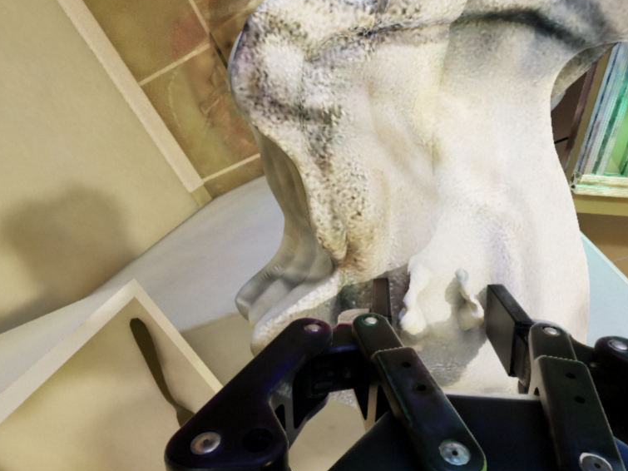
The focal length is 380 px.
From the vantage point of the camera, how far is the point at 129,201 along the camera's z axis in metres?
0.975

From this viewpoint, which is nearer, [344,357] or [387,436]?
[387,436]

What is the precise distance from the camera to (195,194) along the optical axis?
1206mm

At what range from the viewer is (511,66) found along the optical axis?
0.167 m

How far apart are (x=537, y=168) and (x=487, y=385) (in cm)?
10.8

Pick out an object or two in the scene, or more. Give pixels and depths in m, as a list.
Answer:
- dark utensil (148, 354): 0.403 m

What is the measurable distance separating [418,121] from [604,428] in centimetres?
14.8

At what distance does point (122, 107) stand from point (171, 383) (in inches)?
34.68

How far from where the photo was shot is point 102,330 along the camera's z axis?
40.8 cm

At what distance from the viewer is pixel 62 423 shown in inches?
19.26

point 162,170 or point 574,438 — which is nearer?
point 574,438

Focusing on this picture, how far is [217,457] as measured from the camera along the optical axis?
0.249 feet

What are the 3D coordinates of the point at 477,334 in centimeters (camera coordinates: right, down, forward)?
(7.1, 4.2, 15.3)

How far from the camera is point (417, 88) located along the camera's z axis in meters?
0.165

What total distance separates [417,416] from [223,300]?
0.365 meters

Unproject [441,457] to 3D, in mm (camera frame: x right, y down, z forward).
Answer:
(24, 41, 67)

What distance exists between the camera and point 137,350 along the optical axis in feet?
1.354

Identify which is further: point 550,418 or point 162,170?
point 162,170
